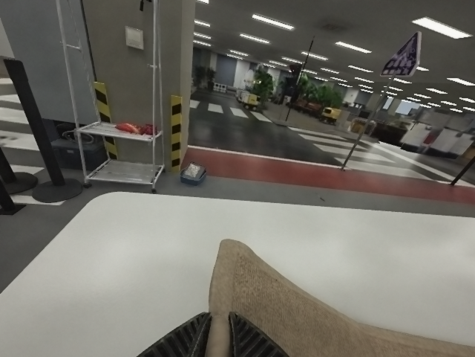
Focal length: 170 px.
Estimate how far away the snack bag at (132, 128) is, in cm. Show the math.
Actual size: about 24.4 cm
Edge pixels: (117, 125), (144, 131)
Apparent size = sqrt((144 - 117)^2 + (131 - 125)^2) = 28 px
Distance = focal length * actual size / apparent size = 170 * 24.4 / 28 = 148.1 cm
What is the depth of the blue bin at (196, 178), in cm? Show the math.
Actual size: about 25.9 cm
Edge pixels: (181, 169), (204, 179)
Apparent size = sqrt((204 - 181)^2 + (179 - 169)^2) = 25 px
Distance = focal length * actual size / apparent size = 170 * 25.9 / 25 = 176.1 cm
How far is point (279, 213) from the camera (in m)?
0.360
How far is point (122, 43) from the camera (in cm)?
134.9
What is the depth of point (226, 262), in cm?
13.1
